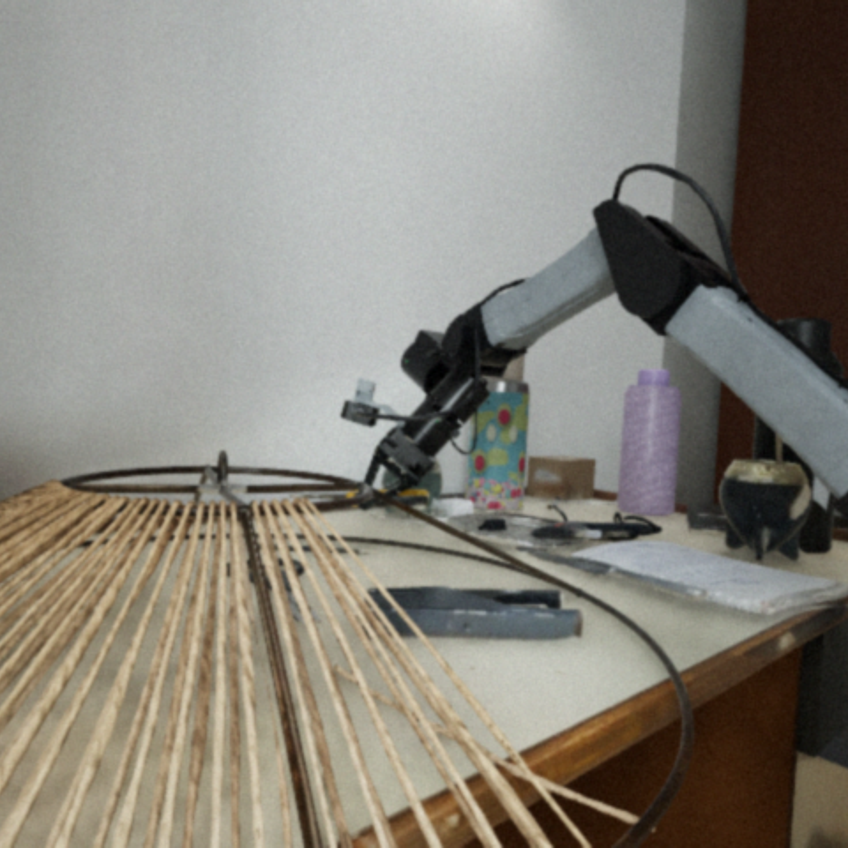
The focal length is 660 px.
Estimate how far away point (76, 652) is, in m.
0.261
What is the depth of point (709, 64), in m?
1.702
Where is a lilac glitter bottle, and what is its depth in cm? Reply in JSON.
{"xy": [642, 431], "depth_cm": 108.4}
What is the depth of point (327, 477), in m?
0.535
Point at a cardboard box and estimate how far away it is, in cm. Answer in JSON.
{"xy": [559, 469], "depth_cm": 119.0}
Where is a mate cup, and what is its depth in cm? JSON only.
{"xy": [758, 511], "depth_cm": 76.5}
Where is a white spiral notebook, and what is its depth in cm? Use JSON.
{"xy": [728, 576], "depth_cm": 65.8}
